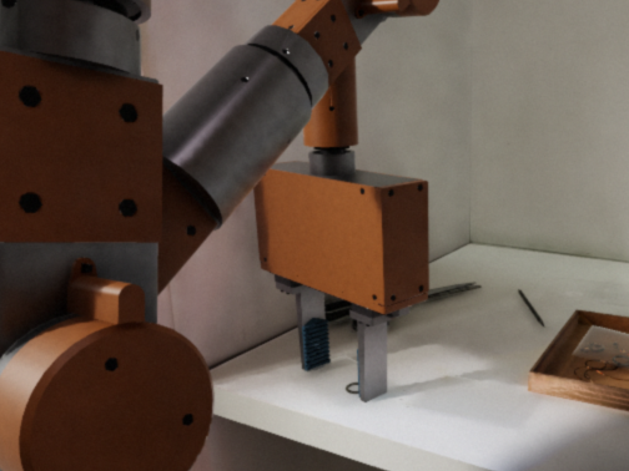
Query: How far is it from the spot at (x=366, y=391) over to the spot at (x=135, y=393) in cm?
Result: 29.4
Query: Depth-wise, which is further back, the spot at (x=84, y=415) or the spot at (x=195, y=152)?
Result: spot at (x=195, y=152)
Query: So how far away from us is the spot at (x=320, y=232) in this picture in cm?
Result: 47.3
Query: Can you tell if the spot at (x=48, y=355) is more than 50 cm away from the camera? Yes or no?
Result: No.
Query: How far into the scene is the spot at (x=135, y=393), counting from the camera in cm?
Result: 21.4
